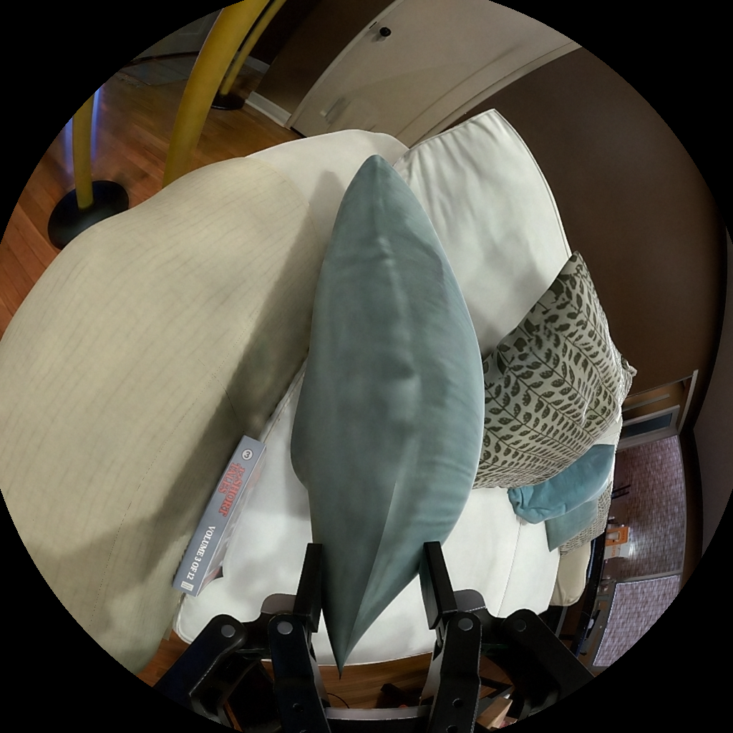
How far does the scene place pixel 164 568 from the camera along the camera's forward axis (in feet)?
0.39

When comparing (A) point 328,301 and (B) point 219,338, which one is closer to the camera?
(B) point 219,338

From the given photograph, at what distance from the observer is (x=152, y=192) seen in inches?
25.50

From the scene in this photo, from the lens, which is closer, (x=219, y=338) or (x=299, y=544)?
(x=219, y=338)

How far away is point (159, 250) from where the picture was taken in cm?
11.9

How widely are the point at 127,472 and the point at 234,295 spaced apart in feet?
0.43

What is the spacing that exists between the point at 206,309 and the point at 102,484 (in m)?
0.12

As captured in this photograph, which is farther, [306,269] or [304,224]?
[306,269]

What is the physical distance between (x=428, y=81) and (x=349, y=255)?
1655mm

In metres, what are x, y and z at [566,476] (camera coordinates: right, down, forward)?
(0.617, 0.339, 0.609)

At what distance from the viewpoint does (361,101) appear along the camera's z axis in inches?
40.11

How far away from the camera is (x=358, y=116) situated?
110.9 cm

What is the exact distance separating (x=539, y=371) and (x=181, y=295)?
38.3 cm

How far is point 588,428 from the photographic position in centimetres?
34.6

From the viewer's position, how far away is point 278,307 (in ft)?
0.70

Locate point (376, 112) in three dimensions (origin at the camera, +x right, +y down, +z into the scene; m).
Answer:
(0.057, -1.505, 1.068)

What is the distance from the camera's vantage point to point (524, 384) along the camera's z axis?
313mm
